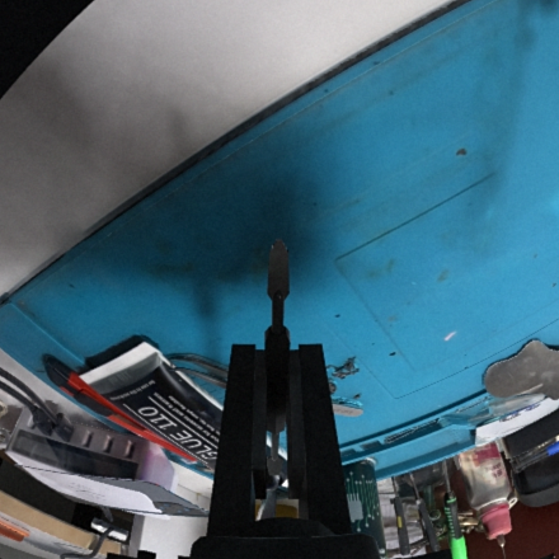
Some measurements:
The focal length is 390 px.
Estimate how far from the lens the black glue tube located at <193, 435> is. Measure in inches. 8 inches.
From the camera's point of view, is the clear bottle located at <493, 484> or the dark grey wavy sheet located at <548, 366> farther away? The clear bottle.
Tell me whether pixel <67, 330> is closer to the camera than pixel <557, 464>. Yes.
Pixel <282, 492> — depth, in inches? 13 inches.
